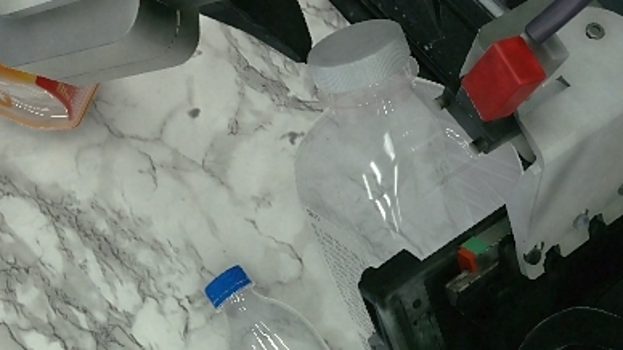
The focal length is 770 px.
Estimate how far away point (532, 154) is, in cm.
23.1
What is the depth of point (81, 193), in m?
0.589
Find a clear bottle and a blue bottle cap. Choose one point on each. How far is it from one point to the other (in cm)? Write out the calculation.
Clear bottle: pixel (264, 339), depth ≈ 48.8 cm
Blue bottle cap: pixel (211, 291), depth ≈ 51.8 cm
Offset in the image plane ≈ 4.3 cm
Depth offset = 51.8 - 48.8 = 3.0 cm
Straight-line distance = √(offset in the image plane² + depth offset²) = √(4.3² + 3.0²) = 5.2 cm
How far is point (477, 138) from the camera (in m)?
0.219
